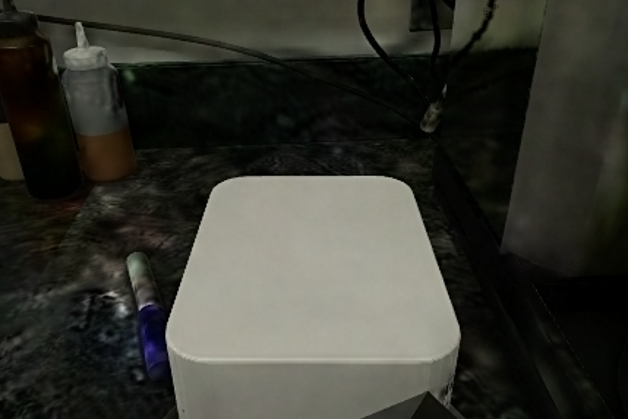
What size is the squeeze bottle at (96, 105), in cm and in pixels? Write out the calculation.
Actual span ~ 16.4 cm
Edge pixels: (76, 22), (116, 181)
Apparent span = sqrt((116 - 76)**2 + (181 - 22)**2) = 164 px
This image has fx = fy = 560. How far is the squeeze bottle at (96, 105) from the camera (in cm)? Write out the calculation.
Distance from the camera = focal length * actual span / apparent span = 560 * 16.4 / 164 = 56.0 cm
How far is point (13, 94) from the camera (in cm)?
51.1
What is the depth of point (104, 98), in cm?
55.4
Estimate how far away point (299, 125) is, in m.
0.661
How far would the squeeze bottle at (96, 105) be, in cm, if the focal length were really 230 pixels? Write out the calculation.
Distance from the camera = focal length * actual span / apparent span = 230 * 16.4 / 164 = 23.0 cm
